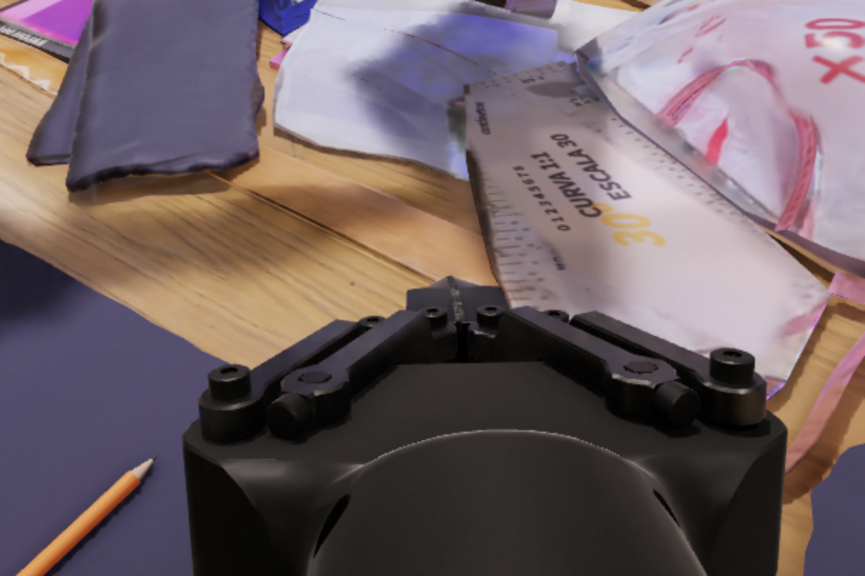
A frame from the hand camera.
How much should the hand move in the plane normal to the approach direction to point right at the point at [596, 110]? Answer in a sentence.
To line the gripper up with the point at [596, 110] in its own frame, it should move 0.133 m right and 0.027 m up.
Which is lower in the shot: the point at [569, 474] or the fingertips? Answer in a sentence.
In the shot, the point at [569, 474] appears lower than the fingertips.
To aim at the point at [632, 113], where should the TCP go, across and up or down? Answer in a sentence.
To point right at the point at [632, 113], I need to shift 0.155 m right and 0.027 m up.
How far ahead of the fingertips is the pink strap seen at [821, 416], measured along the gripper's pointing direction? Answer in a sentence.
Ignoring sideways offset, the pink strap seen at [821, 416] is ahead of the fingertips along the gripper's pointing direction by 0.119 m.
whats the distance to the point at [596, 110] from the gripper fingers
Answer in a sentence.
The distance separating the point at [596, 110] from the fingertips is 0.400 m.
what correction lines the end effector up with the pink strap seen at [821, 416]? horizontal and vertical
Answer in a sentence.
The horizontal and vertical correction to target the pink strap seen at [821, 416] is 0.186 m right and 0.102 m down.
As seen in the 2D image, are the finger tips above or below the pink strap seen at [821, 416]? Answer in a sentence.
The finger tips appear above the pink strap seen at [821, 416] in the 2D image.
